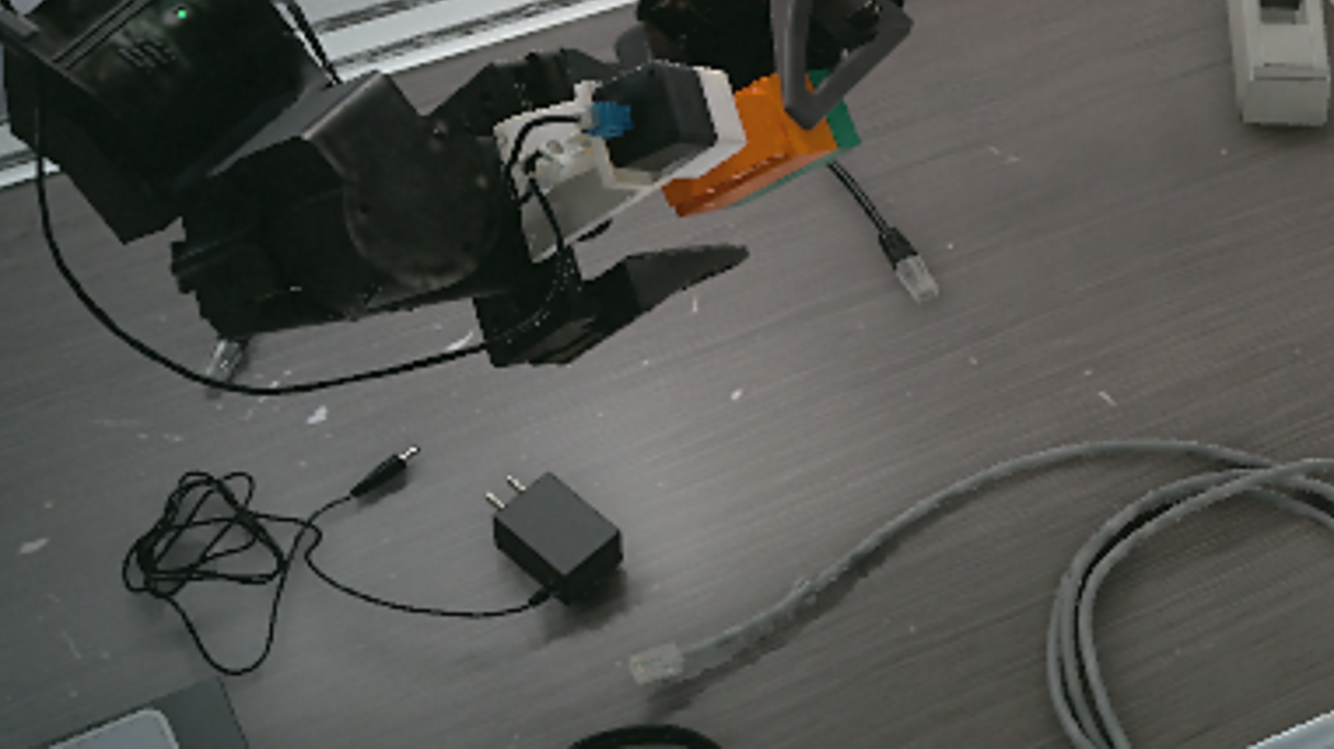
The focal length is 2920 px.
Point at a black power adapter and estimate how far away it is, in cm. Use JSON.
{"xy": [586, 547], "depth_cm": 129.9}
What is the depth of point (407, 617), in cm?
129.7
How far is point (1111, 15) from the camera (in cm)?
159.1
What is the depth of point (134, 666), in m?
1.268
